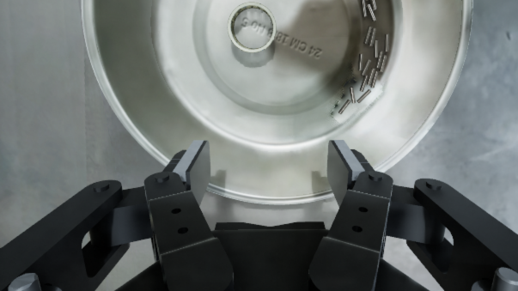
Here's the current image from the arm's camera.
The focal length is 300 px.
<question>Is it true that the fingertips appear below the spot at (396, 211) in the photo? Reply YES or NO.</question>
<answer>NO</answer>
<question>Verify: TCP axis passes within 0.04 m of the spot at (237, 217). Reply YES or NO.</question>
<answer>NO</answer>
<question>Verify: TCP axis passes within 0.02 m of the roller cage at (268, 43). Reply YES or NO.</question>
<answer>NO</answer>
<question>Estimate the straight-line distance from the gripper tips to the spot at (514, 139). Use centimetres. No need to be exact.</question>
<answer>23 cm</answer>
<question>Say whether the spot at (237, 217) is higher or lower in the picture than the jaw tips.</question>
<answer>lower</answer>
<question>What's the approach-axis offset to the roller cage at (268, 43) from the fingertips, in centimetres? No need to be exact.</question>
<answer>7 cm</answer>
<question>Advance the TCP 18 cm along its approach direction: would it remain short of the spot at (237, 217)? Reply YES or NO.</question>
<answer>NO</answer>
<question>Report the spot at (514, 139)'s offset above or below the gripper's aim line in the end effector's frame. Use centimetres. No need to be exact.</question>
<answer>down: 3 cm</answer>
